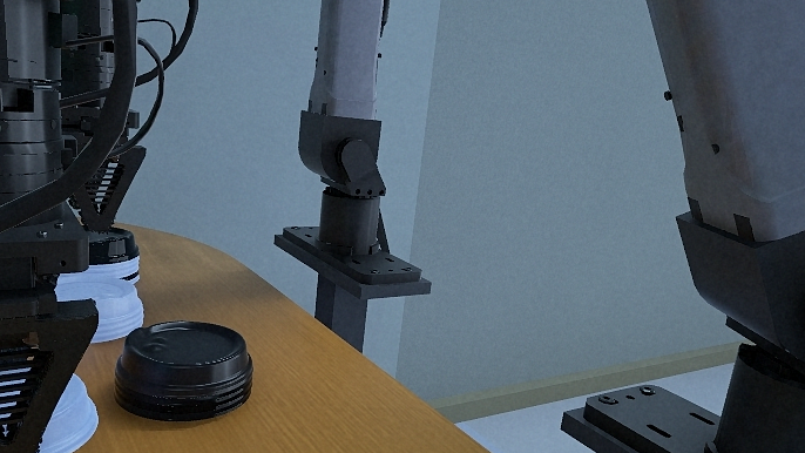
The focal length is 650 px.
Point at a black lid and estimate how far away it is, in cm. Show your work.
Location: (161, 358)
Opposite edges: (117, 359), (252, 359)
Apparent size = 252 - 117 = 135 px
Real size: about 7.9 cm
Distance from the camera = focal length * real size / apparent size = 650 * 7.9 / 135 = 38.0 cm
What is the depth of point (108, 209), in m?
0.539
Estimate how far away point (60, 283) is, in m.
0.500
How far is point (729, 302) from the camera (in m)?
0.304
